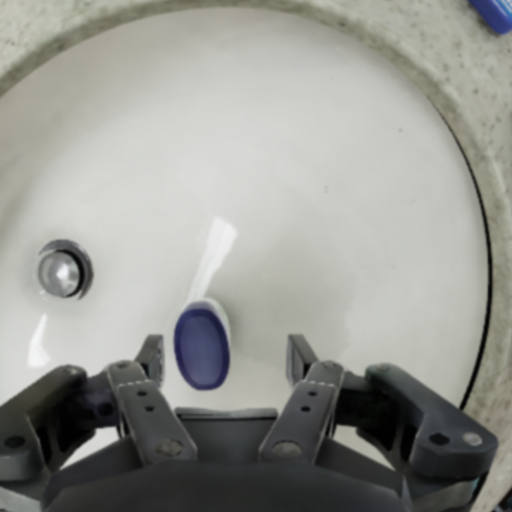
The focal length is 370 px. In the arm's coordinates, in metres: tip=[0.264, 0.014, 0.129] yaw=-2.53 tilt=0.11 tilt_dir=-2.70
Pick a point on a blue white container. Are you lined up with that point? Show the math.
Blue white container: pixel (209, 342)
Going straight down, the gripper lands at: (216, 319)
Error right in the picture ≈ -0.005 m
Error up in the picture ≈ -0.015 m
Picture right, in the arm's axes = (cos(yaw), sin(yaw)) = (cos(-2.53), sin(-2.53)) = (-0.819, -0.574)
Picture up, in the arm's axes = (-sin(yaw), cos(yaw)) = (0.574, -0.819)
Move = error right × picture right + error up × picture up = -0.005 × (-0.819, -0.574) + (-0.015) × (0.574, -0.819) = (-0.005, 0.015) m
Target = tip + move = (0.264, 0.014) + (-0.005, 0.015) = (0.259, 0.029) m
Distance to move = √((-0.005)² + 0.015²) = 0.016 m
Lined up (within 0.02 m)? 0.016 < 0.02, so yes
